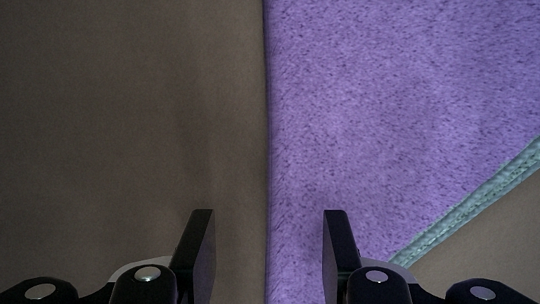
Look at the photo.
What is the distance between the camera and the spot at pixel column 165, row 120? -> roughly 0.140 m
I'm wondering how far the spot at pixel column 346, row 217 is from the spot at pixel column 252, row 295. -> roughly 0.055 m
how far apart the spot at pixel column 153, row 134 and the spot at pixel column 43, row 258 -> roughly 0.062 m
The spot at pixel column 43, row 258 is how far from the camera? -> roughly 0.153 m
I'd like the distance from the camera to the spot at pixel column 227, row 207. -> roughly 0.146 m
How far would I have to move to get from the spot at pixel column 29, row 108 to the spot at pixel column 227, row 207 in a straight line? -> roughly 0.071 m
